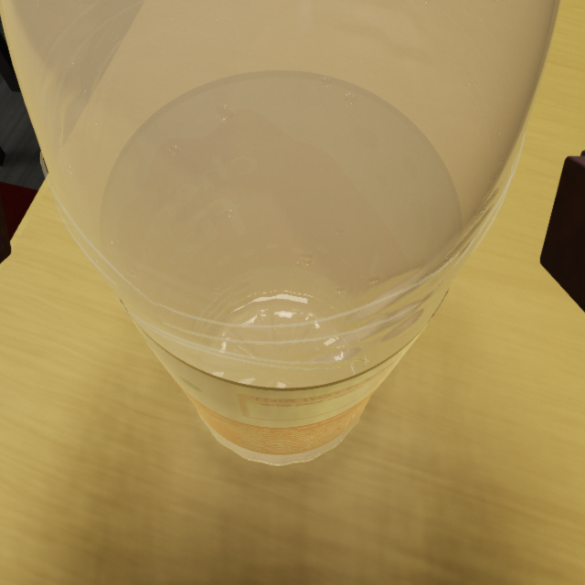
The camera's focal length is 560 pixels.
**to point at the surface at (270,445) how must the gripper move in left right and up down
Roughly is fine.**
left 0 centimetres; down 8 centimetres

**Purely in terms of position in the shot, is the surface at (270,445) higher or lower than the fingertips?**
lower

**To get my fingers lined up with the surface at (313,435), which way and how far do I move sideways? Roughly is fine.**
right 1 centimetre

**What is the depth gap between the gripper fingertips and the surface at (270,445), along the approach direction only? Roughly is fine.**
2 centimetres

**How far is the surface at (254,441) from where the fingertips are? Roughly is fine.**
8 centimetres

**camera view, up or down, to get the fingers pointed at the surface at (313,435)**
down

